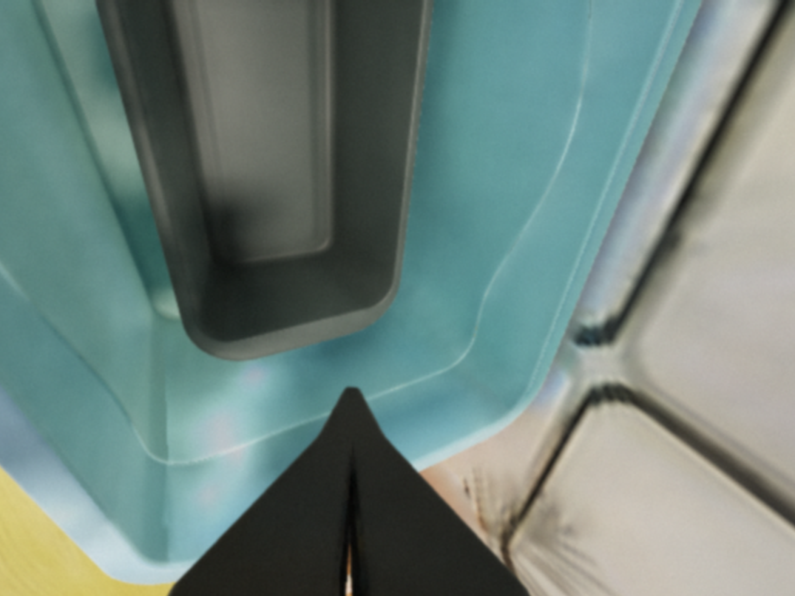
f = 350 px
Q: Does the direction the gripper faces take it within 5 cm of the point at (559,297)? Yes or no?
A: No.
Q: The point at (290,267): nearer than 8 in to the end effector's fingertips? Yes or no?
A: Yes.
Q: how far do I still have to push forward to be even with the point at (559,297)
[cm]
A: 6.0 cm.
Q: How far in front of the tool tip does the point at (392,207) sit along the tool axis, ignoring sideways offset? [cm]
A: 12.0 cm.
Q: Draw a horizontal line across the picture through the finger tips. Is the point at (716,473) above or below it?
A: Below.
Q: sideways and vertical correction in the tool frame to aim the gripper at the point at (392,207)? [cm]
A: Right: 2.3 cm / up: 3.7 cm.
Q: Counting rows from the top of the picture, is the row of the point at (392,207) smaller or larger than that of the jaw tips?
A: Smaller.
